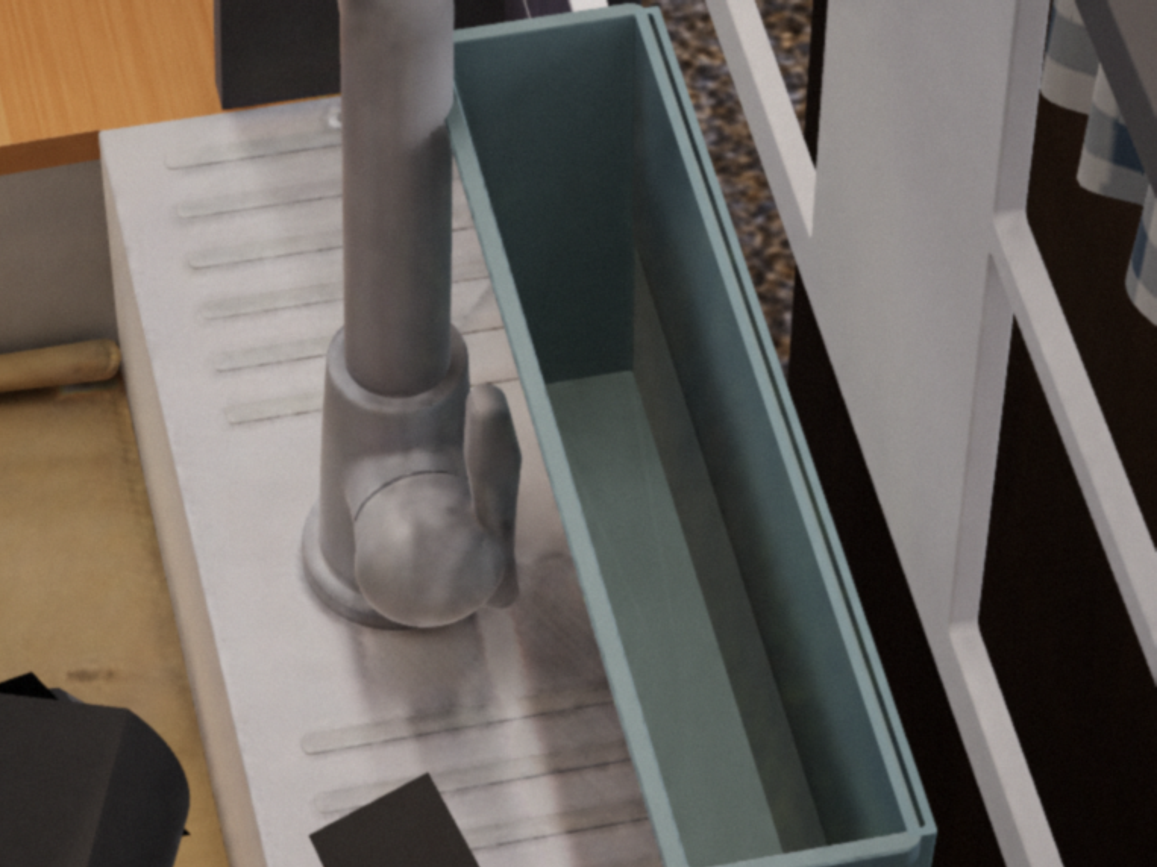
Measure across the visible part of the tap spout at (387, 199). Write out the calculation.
Real span ≈ 2.5 cm
Edge pixels: (343, 199), (451, 199)
Apparent span = 451 - 343 = 108 px
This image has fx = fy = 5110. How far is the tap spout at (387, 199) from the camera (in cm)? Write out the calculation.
Depth = focal length × real span / apparent span = 5110 × 2.5 / 108 = 118.3 cm
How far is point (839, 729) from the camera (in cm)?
108.6
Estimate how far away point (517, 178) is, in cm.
121.3
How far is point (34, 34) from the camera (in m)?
1.417
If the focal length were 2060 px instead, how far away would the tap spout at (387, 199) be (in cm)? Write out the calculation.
Depth = focal length × real span / apparent span = 2060 × 2.5 / 108 = 47.7 cm
